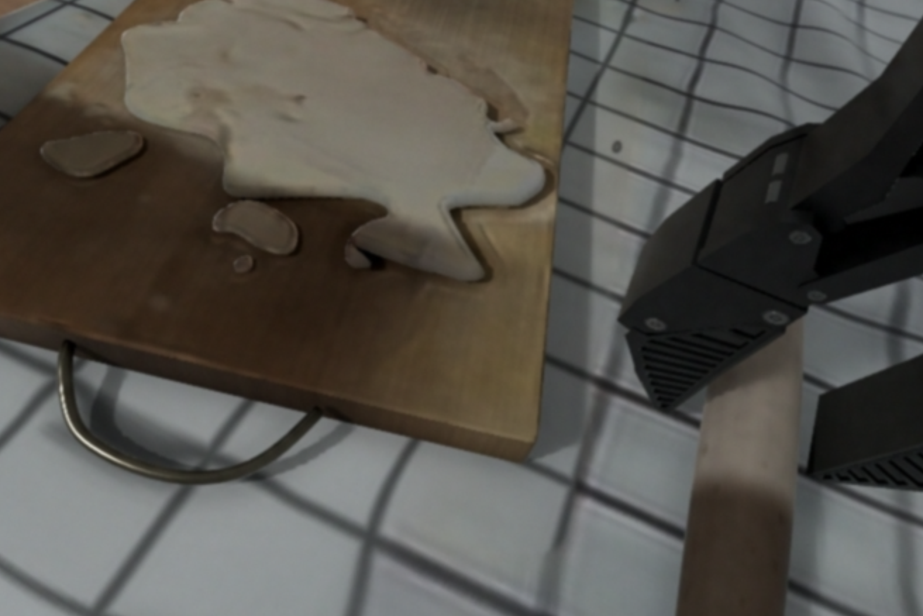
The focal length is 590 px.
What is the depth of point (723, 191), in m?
0.12
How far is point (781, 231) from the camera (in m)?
0.10
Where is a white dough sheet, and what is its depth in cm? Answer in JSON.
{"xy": [216, 69], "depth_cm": 23.0}
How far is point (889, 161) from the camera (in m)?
0.09
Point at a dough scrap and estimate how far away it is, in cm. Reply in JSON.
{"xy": [250, 217], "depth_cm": 19.0}
